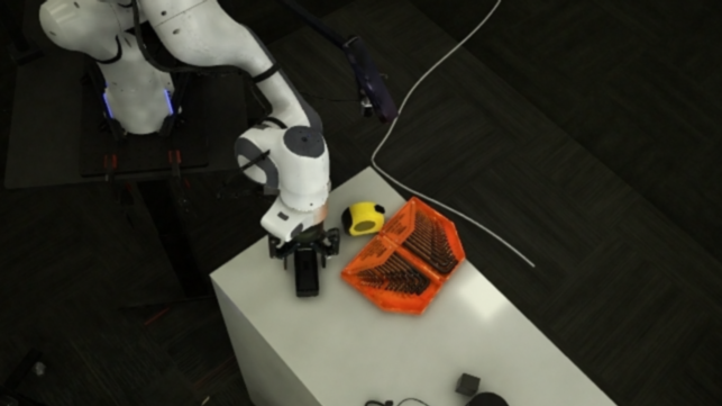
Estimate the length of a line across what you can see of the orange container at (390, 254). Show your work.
Physical size: about 18.4 cm
Opposite edges: (377, 235), (442, 285)
Size in the image = sqrt((442 - 377)^2 + (285 - 235)^2) = 82 px
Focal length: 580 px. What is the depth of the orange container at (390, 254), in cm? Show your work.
Distance = focal length * physical size / size in the image = 580 * 18.4 / 82 = 130.1 cm
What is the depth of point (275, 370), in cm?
131.1
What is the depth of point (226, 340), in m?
2.244
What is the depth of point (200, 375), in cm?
216.8
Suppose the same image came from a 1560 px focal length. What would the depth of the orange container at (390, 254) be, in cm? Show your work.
Distance = focal length * physical size / size in the image = 1560 * 18.4 / 82 = 350.0 cm
